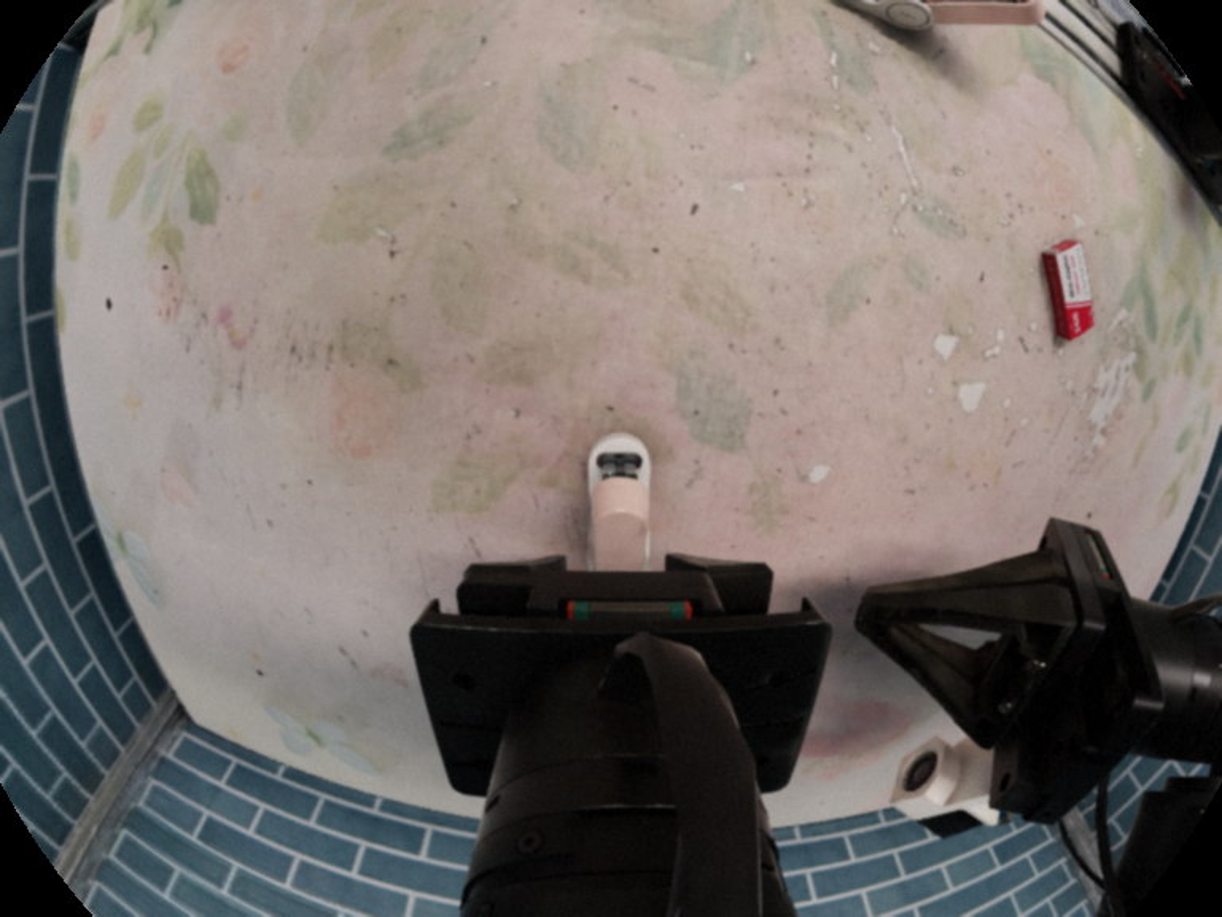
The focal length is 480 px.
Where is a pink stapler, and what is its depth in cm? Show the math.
Location: (611, 499)
Endpoints: (588, 501), (649, 502)
Size in the image = sqrt((649 - 588)**2 + (502 - 501)**2) = 61 px
True size ~ 2.2 cm
Depth = focal length * true size / size in the image = 480 * 2.2 / 61 = 17.3 cm
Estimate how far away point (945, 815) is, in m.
0.133
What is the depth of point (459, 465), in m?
0.215
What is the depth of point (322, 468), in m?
0.215
